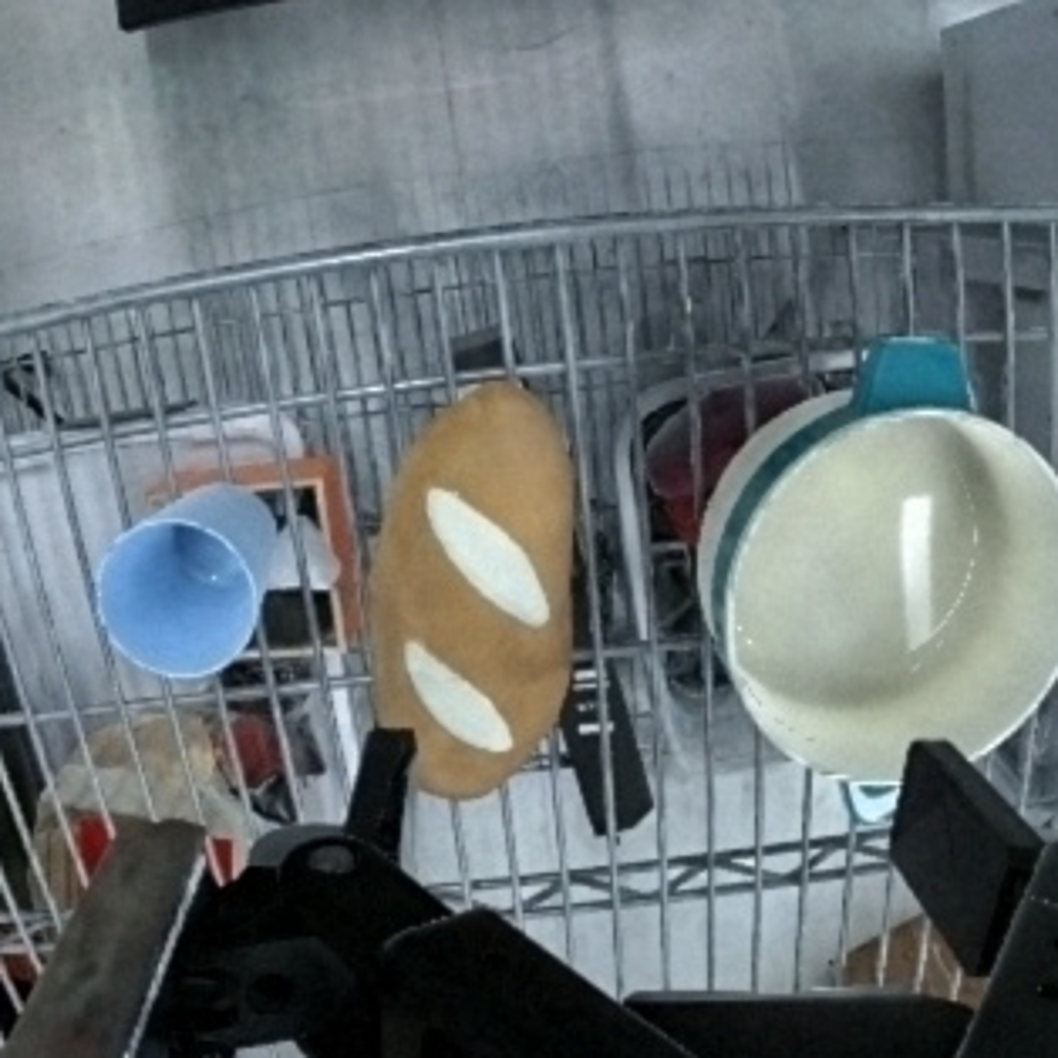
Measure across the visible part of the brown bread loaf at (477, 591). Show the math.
True size ~ 6.3 cm
Opposite edges: (367, 591), (568, 591)
Size in pixels = 568 - 367 = 201 px
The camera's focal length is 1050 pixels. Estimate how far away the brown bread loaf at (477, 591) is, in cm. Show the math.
Distance from the camera = focal length * true size / size in pixels = 1050 * 6.3 / 201 = 32.9 cm
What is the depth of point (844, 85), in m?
0.898
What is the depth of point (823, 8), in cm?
86.5
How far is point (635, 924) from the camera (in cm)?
131.1
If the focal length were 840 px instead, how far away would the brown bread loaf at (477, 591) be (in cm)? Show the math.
Distance from the camera = focal length * true size / size in pixels = 840 * 6.3 / 201 = 26.3 cm
